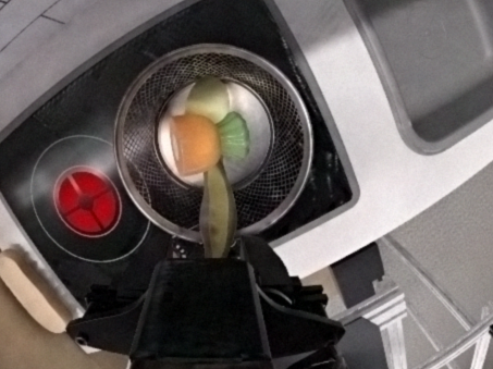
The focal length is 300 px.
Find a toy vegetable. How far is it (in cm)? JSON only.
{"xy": [204, 135], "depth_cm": 16.2}
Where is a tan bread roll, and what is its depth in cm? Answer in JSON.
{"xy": [46, 314], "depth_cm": 23.0}
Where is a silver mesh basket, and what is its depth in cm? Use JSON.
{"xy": [243, 171], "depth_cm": 20.6}
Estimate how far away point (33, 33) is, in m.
0.165
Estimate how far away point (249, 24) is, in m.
0.179
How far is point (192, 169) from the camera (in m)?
0.166
